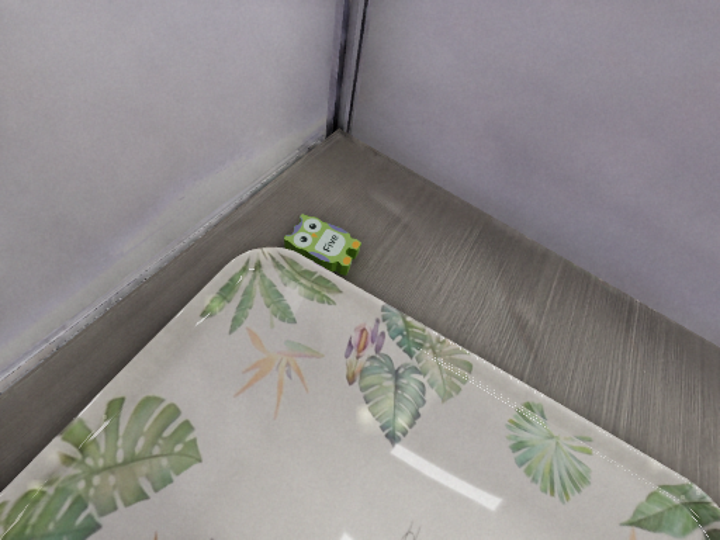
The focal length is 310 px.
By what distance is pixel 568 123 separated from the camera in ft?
1.03

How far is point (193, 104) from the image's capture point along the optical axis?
10.27 inches

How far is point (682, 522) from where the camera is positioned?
0.24 m

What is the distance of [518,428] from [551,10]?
13.82 inches

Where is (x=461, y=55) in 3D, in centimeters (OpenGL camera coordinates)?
(10.6, 22.3, -32.7)

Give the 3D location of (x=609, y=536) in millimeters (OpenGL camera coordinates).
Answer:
(180, -192, -227)

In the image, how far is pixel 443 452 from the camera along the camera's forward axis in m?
0.24

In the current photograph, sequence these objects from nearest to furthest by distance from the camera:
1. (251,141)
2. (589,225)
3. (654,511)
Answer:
(654,511)
(251,141)
(589,225)

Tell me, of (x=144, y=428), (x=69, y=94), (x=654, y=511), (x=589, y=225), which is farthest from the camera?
(x=589, y=225)

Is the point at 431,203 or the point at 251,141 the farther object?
the point at 431,203

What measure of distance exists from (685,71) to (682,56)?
1.1cm

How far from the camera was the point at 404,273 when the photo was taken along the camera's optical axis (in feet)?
1.05

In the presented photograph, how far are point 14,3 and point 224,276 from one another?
18.5 cm

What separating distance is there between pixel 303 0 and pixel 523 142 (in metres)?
0.27

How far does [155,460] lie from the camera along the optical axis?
209 millimetres

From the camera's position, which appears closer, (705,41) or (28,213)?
(28,213)

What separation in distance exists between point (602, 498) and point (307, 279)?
29.0cm

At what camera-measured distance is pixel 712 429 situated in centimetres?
28.7

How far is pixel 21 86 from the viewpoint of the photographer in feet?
0.56

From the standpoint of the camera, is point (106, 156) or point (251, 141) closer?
point (106, 156)

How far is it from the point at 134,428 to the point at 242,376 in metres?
0.07

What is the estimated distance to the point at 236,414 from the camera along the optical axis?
22.9 centimetres

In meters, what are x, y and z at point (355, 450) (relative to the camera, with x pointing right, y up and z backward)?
(-0.004, -0.132, -0.229)
